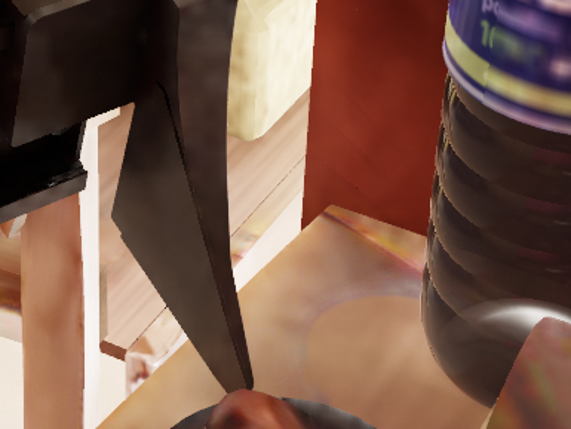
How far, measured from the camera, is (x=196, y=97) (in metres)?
0.501

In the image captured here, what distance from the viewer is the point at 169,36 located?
0.490 metres

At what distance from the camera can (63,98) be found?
50.0 cm

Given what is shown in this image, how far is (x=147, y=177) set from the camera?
1.727 feet

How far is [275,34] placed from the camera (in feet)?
5.604

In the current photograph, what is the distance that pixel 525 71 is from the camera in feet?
1.540

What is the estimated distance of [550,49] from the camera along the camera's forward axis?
0.462 m

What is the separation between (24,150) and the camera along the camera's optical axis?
21.40 inches

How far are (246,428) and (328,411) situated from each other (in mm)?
24

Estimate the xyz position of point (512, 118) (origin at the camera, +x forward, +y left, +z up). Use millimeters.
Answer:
(479, -60, 25)

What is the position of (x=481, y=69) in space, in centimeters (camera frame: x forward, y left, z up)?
(48.0, -5.2, 3.8)

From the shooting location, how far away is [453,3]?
1.606ft

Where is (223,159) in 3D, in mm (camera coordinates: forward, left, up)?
(511, 18, 16)

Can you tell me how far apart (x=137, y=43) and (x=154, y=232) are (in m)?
0.062
